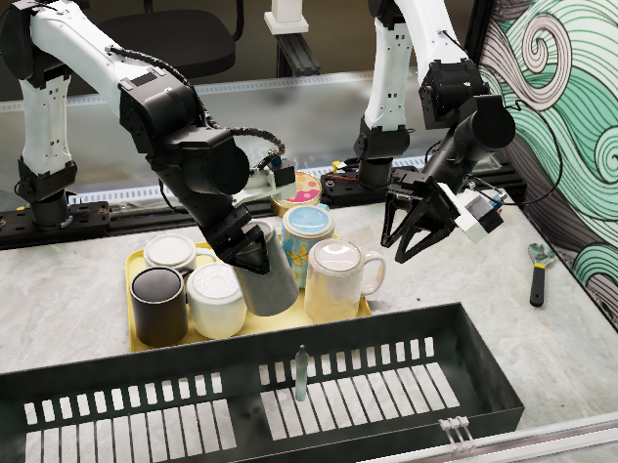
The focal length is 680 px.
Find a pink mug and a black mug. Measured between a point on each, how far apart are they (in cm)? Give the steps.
Pink mug: at (330, 291), depth ≈ 101.2 cm
Black mug: at (167, 321), depth ≈ 98.9 cm
Difference across the image ≈ 24.3 cm
Depth difference = 101.2 − 98.9 = 2.3 cm
Distance = √(difference across the image² + depth difference²) = √(24.3² + 2.3²) = 24.4 cm
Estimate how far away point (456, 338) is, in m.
0.607
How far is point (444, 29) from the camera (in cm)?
95.2
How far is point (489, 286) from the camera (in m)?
1.144
